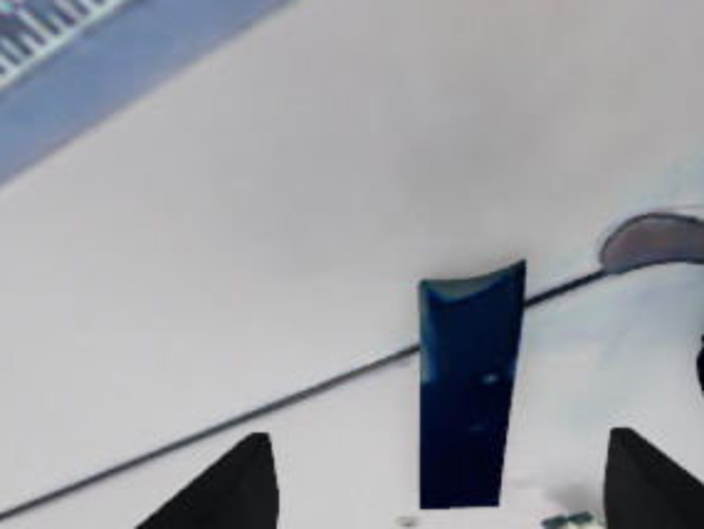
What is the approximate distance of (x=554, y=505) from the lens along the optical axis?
0.733 ft

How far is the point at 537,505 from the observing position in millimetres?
224

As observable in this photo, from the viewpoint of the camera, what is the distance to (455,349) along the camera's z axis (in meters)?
0.171

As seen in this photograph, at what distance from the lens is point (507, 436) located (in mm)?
200

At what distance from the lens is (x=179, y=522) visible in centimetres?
8.3

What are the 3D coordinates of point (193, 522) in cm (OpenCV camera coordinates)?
(-1.6, 2.7, 8.2)

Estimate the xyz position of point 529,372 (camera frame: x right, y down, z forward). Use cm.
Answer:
(4.4, 2.6, 18.2)

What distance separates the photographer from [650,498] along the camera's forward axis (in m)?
0.086

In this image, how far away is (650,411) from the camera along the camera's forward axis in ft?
0.622

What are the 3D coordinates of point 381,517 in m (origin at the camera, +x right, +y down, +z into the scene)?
(0.010, 0.078, 0.233)

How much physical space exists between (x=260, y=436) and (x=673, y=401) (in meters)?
0.123

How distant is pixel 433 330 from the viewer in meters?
0.168

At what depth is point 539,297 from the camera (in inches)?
6.47
